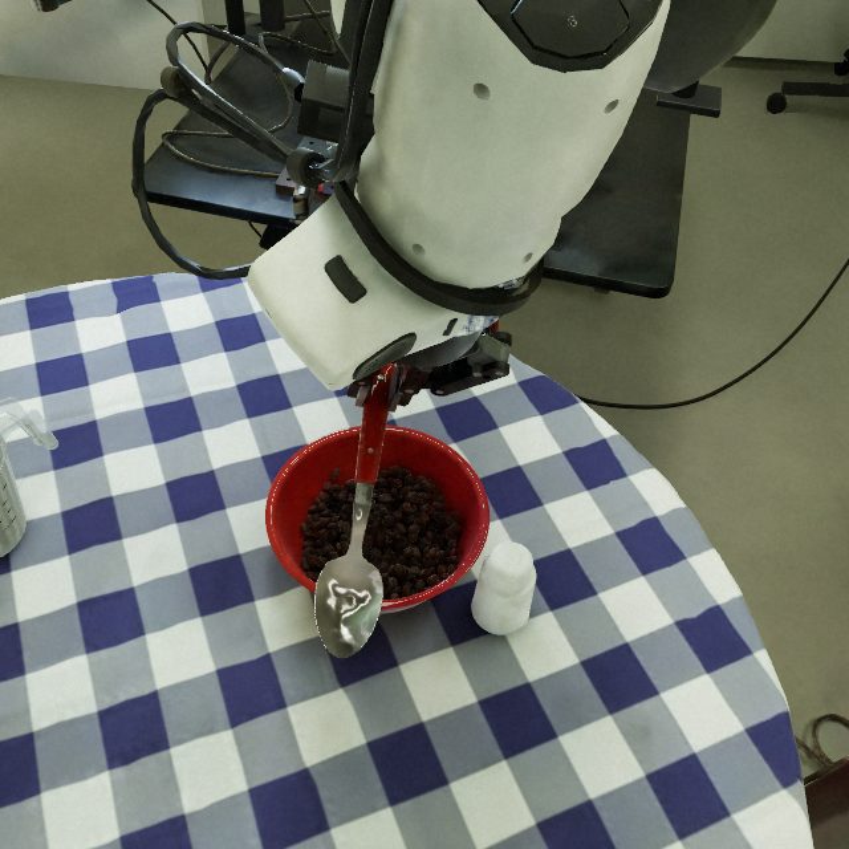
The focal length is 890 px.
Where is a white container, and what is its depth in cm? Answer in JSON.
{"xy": [514, 587], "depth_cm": 60.9}
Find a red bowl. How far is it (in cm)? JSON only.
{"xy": [407, 443], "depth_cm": 70.3}
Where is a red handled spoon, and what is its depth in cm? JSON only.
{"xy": [353, 581], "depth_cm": 54.2}
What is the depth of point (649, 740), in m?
0.605
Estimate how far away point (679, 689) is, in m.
0.630
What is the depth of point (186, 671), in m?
0.620
